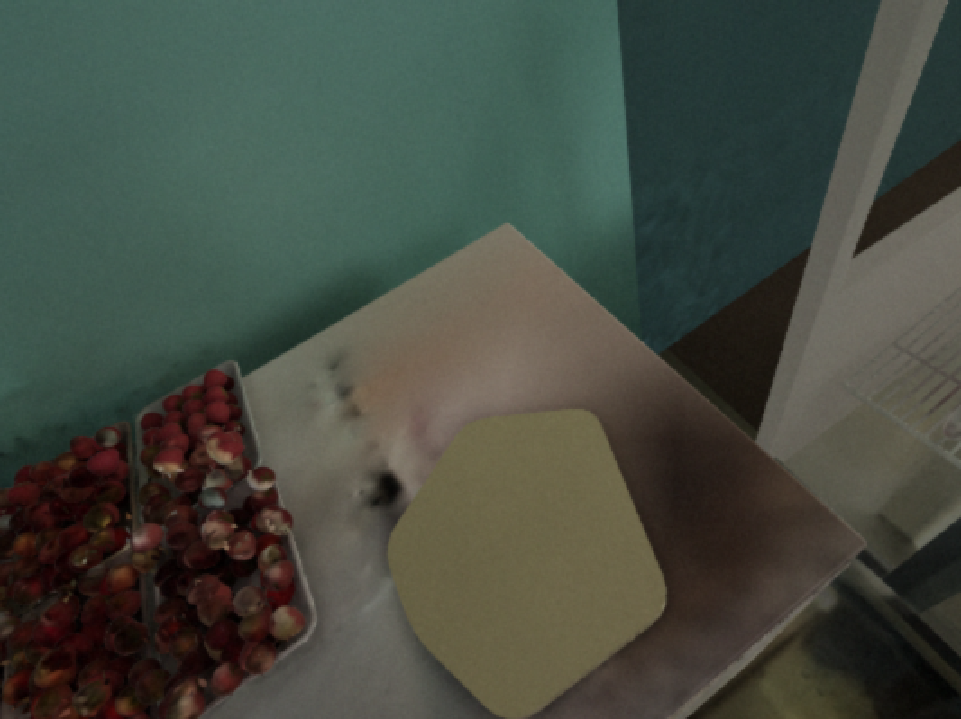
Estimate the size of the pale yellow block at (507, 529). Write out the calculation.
Real span: about 27.2 cm
Endpoints: (465, 426), (571, 686)
Apparent span = sqrt((571 - 465)^2 + (686 - 426)^2) = 281 px
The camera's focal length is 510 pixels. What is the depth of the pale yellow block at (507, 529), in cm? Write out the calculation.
Distance = focal length * real span / apparent span = 510 * 27.2 / 281 = 49.4 cm
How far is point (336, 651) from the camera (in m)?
0.485
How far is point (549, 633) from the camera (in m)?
0.436
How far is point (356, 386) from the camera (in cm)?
68.0
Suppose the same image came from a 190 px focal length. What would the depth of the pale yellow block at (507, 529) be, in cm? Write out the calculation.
Distance = focal length * real span / apparent span = 190 * 27.2 / 281 = 18.4 cm
